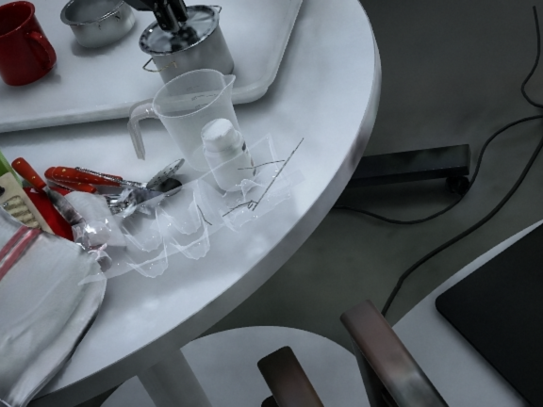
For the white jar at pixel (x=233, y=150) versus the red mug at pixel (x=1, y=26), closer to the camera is the white jar.
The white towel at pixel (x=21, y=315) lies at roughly one hundred centimetres from the camera.
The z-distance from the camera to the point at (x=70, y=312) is one hundred two centimetres.
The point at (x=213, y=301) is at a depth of one hundred one centimetres.
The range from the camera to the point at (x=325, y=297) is two hundred one centimetres.
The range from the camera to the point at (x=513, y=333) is one hundred twenty-seven centimetres.
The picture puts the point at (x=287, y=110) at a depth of one hundred twenty centimetres.
